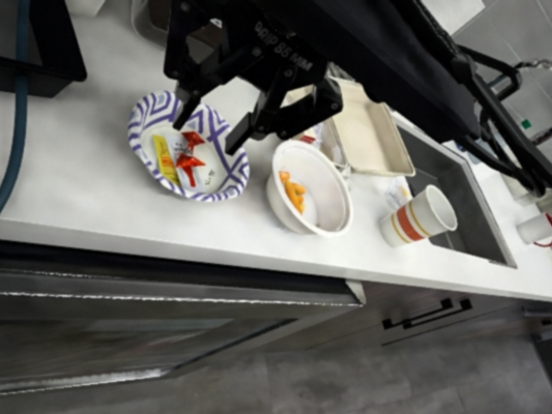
- Report the point-to-point distance between the white bowl @ (332, 195) and the paper cup @ (407, 220).
- 0.163 m
- How far from the camera would you say the appliance door @ (15, 295) is?
- 0.341 m
- Depth reading at the white bowl @ (332, 195)?
- 0.577 m
- Is the separation between the paper cup @ (407, 220) and the camera under 1 m?
- yes
